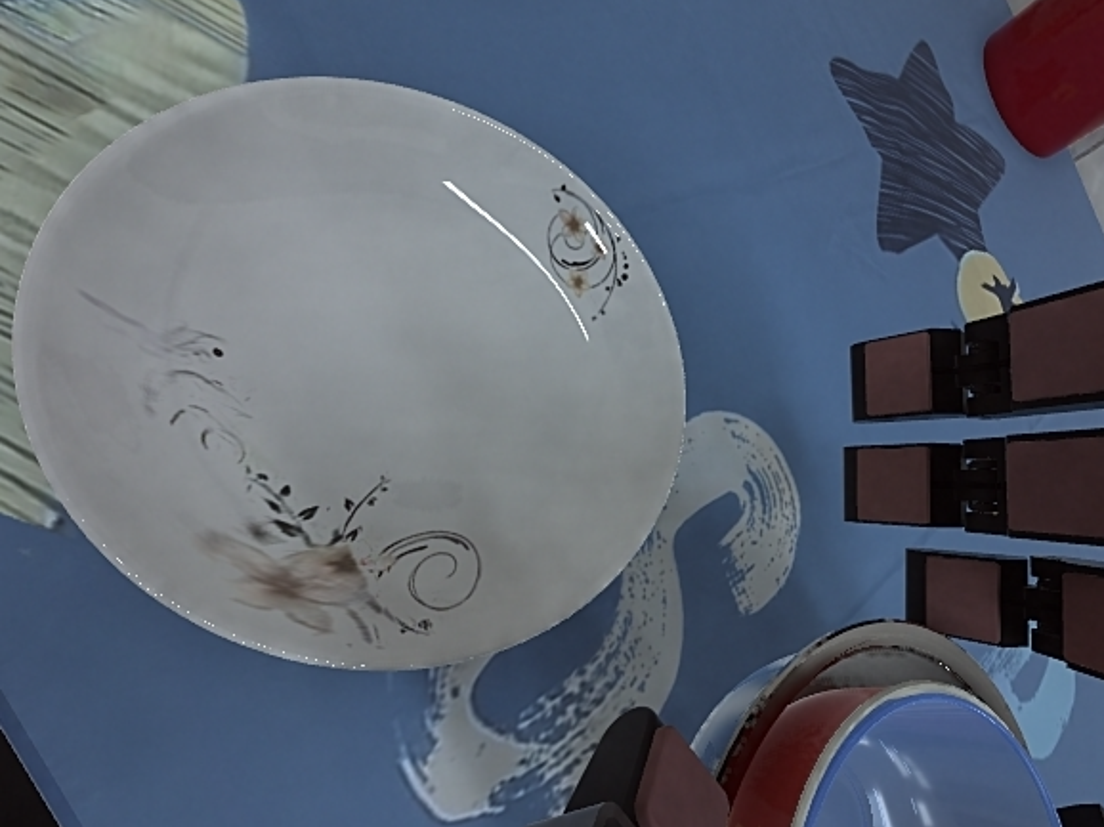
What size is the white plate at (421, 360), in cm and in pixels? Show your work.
Physical size ≈ 17.0 cm
Opposite edges: (217, 635), (479, 112)
Size in pixels = √((479 − 217)² + (635 − 112)²) = 585 px
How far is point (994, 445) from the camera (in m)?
0.144
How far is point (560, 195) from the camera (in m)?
0.181
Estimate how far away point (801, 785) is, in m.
0.112
